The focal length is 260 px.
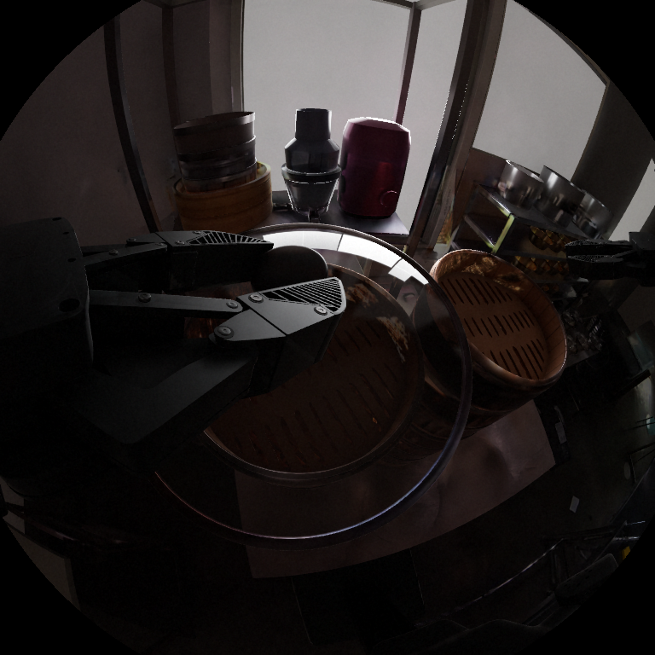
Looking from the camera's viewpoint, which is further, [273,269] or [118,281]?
[273,269]

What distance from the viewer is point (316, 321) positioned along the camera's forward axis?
88 mm

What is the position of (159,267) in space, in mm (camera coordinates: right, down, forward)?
(-79, -28, 101)

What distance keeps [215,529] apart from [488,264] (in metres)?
0.420

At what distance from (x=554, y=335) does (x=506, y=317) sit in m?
0.079

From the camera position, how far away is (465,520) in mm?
490

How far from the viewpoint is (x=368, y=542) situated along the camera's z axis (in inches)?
18.36

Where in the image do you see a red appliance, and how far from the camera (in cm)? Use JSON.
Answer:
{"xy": [378, 149], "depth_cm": 49.9}

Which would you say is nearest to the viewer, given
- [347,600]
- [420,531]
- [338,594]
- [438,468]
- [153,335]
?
[153,335]

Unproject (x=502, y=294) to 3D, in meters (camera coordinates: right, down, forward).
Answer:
(0.258, -0.048, 0.320)

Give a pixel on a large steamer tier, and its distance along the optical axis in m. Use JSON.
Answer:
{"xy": [227, 199], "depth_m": 0.512}

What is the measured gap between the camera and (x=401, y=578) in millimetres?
765

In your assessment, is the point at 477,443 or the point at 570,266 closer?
the point at 570,266

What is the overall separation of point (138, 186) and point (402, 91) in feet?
2.432

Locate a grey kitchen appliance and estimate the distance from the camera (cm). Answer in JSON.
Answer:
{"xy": [305, 162], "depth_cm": 51.1}

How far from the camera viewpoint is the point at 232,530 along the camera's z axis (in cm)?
10.1

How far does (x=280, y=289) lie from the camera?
0.326ft

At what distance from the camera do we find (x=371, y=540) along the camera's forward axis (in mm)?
470

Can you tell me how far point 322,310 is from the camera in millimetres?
96

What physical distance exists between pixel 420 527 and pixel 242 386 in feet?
2.264
